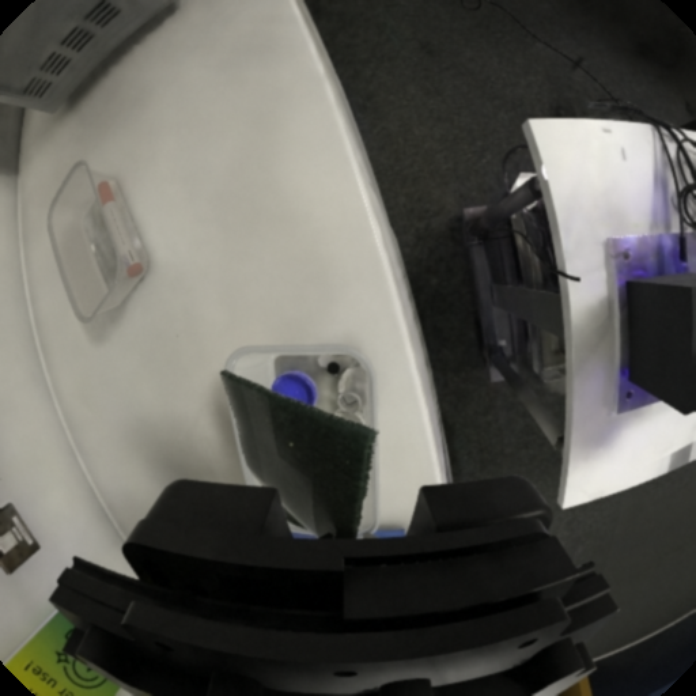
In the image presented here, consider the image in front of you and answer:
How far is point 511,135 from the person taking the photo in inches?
35.51

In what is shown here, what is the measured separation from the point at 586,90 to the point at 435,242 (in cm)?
101.8

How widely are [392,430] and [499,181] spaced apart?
108.0 cm

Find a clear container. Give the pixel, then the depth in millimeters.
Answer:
(90, 211), 292 millimeters

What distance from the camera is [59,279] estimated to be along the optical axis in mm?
330

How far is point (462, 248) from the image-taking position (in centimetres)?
104.3

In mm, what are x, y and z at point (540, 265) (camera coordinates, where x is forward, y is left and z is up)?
(816, -569, 243)

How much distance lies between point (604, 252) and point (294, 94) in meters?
0.411

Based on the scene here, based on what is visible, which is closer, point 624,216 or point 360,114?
point 624,216

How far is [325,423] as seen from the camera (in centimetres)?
13.2

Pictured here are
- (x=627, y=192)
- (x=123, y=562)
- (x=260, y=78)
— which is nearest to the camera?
(x=260, y=78)

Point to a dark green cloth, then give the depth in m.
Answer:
(331, 450), 0.132 m

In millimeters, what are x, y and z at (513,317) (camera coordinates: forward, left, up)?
(972, -548, 101)

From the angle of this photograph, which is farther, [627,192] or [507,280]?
[507,280]

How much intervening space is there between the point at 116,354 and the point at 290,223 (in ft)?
0.894

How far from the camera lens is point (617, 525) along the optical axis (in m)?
1.124

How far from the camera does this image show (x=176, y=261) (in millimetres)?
281

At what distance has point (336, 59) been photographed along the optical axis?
0.946 m

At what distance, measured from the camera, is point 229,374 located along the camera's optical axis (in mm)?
186
